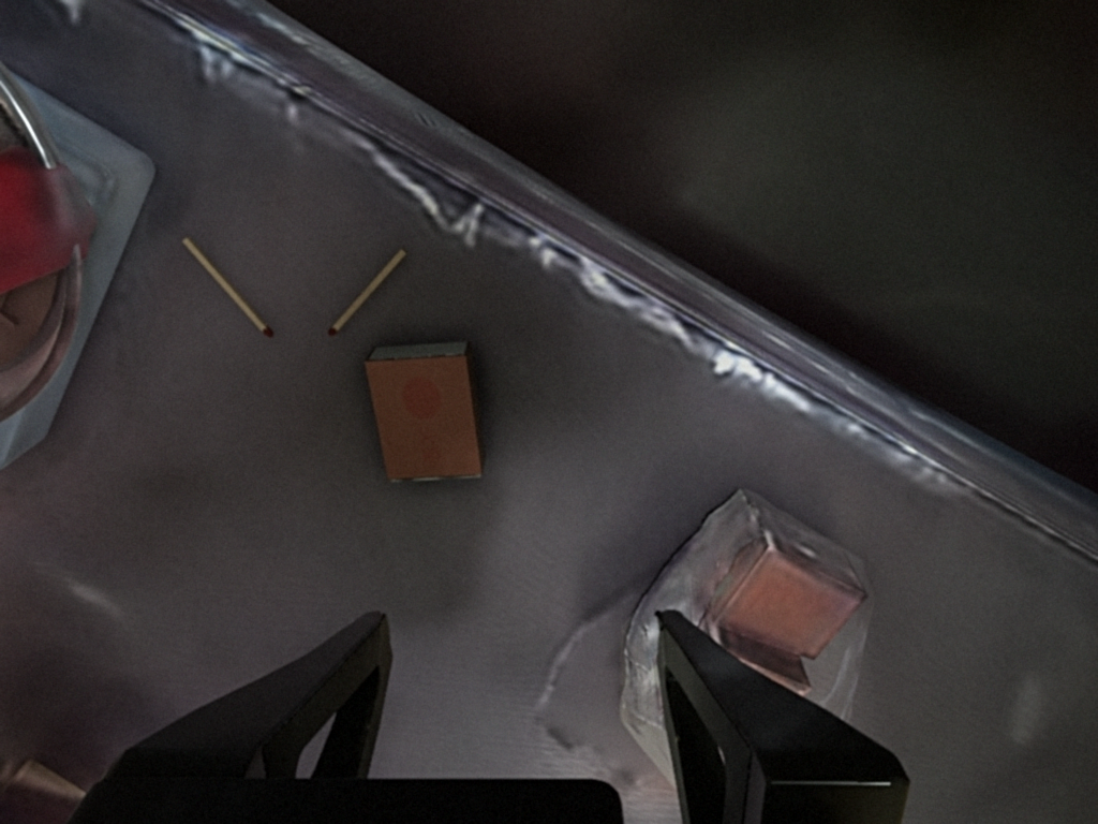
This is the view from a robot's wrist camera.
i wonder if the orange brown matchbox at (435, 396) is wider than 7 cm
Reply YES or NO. NO
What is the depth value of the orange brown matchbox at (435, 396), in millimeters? 265 mm
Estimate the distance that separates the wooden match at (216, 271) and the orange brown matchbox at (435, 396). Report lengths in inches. 3.4 in
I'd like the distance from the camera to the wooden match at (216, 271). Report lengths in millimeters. 260 mm
